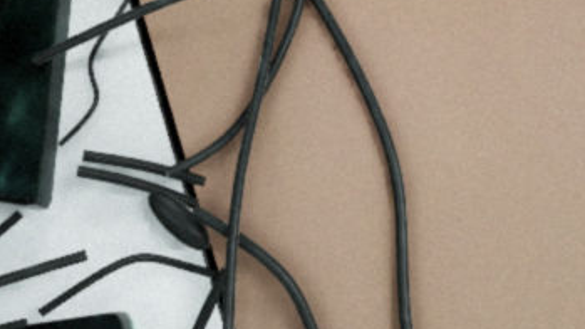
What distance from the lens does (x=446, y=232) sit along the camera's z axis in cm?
40.0

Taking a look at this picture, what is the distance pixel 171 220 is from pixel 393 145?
12.2 centimetres

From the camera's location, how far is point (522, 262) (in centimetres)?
39.9

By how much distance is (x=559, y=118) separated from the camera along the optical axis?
412mm

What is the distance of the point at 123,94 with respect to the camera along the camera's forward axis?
16.14 inches

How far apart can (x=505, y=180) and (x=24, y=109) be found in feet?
0.829

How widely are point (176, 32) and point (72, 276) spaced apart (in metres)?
0.141

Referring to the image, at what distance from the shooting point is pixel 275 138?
40.6 centimetres

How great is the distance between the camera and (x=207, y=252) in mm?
426

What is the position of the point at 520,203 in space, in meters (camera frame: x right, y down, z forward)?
(0.122, 0.021, 0.404)

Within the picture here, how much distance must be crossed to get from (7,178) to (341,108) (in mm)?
175

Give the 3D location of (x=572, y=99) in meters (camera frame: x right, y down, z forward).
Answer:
(0.153, -0.035, 0.414)

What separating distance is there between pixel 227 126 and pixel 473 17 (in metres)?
0.149

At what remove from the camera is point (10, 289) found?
15.42 inches

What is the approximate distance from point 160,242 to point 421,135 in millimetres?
151

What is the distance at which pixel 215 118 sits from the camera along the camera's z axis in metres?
0.406

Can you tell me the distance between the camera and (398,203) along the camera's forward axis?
396 millimetres

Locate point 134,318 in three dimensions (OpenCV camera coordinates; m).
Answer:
(-0.081, 0.079, 0.391)
